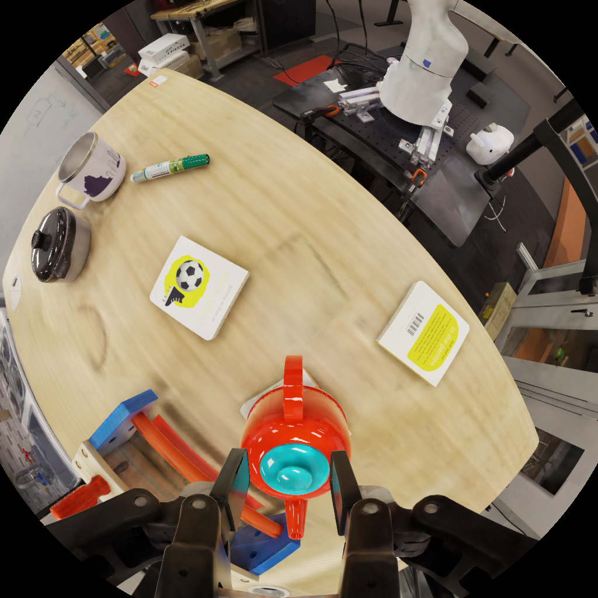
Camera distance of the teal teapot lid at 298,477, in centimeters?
Approx. 13.9 cm.
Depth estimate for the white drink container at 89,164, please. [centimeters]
Approx. 19.5 cm.
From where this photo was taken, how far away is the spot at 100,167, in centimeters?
Approx. 21.5 cm.
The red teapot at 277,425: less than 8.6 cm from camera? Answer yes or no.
No.
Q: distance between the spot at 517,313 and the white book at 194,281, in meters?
Approx. 1.593 m.
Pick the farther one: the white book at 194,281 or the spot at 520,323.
The spot at 520,323.
